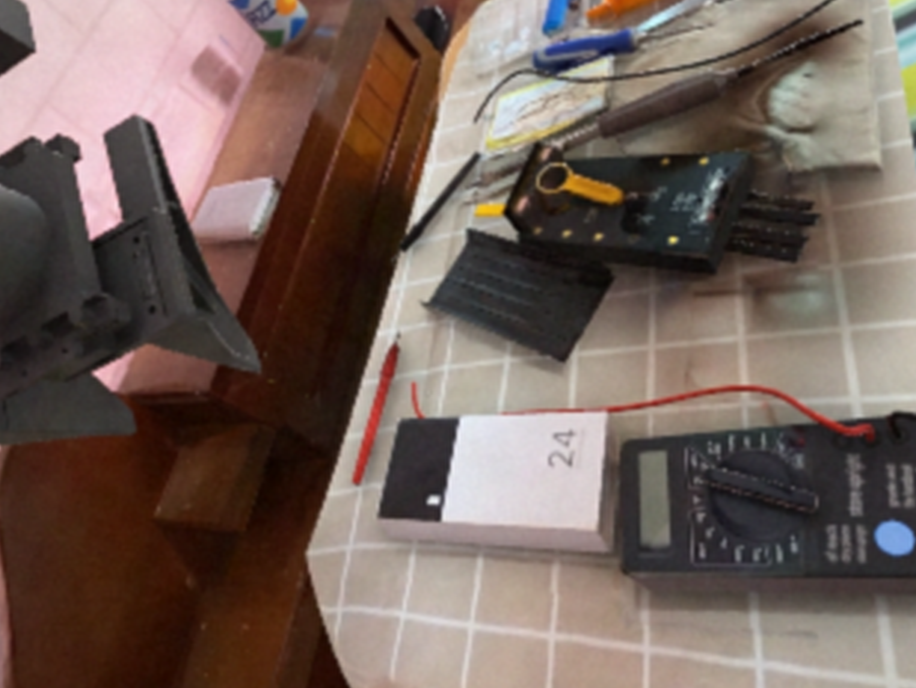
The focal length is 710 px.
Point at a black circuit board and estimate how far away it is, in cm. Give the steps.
Pixel: (689, 191)
Edges: (507, 204), (817, 217)
Span in the image = sqrt((817 - 507)^2 + (217 - 204)^2) = 310 px
Actual span: about 17.8 cm
Depth = focal length * actual span / span in the image = 710 * 17.8 / 310 = 40.8 cm
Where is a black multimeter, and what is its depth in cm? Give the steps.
Pixel: (828, 517)
Edges: (790, 424), (790, 593)
Span in the image = 593 - 424 = 169 px
Actual span: about 6.9 cm
Depth = focal length * actual span / span in the image = 710 * 6.9 / 169 = 29.0 cm
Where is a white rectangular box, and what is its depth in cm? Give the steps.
Pixel: (529, 493)
Edges: (493, 545), (502, 415)
Span in the image = sqrt((502 - 493)^2 + (545 - 415)^2) = 130 px
Actual span: about 6.8 cm
Depth = focal length * actual span / span in the image = 710 * 6.8 / 130 = 37.1 cm
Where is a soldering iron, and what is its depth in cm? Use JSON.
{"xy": [615, 126], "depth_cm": 47.5}
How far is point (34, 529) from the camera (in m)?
0.572
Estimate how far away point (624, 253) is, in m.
0.422
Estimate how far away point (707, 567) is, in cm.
30.0
